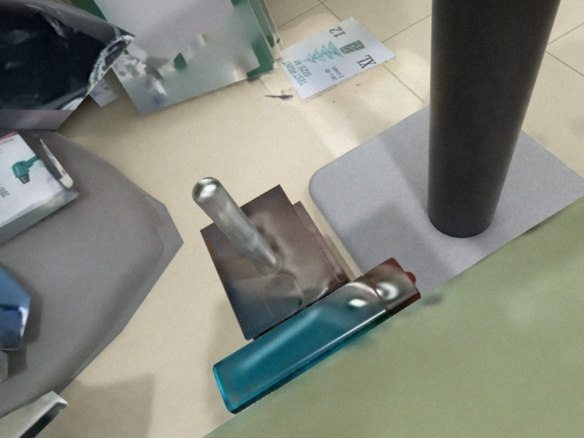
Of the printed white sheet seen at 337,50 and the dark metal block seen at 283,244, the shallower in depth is the dark metal block.
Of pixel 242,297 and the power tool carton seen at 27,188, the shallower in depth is pixel 242,297.
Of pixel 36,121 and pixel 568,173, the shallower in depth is pixel 568,173.
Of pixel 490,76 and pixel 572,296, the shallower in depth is pixel 572,296.
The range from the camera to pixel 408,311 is 151mm.
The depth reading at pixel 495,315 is 141mm.
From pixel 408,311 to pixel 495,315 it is 30mm.
